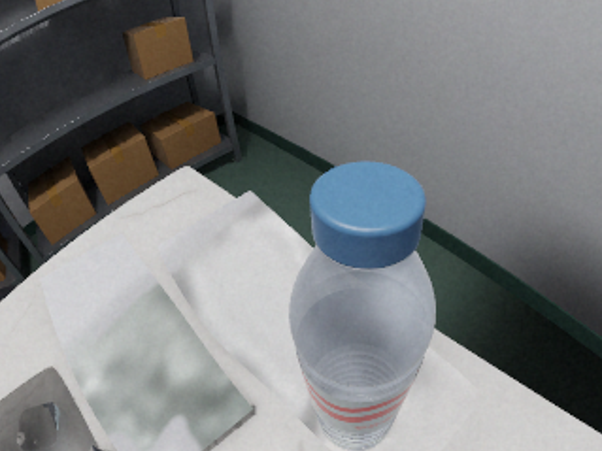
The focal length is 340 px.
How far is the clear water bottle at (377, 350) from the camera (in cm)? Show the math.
Actual size: about 4.5 cm
Edges: (294, 346), (424, 353)
Size in pixels = sqrt((424 - 294)^2 + (353 - 346)^2) = 130 px
Depth = focal length * actual size / size in pixels = 340 * 4.5 / 130 = 11.8 cm
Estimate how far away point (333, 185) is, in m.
0.09
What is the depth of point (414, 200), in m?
0.08
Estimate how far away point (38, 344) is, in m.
0.28
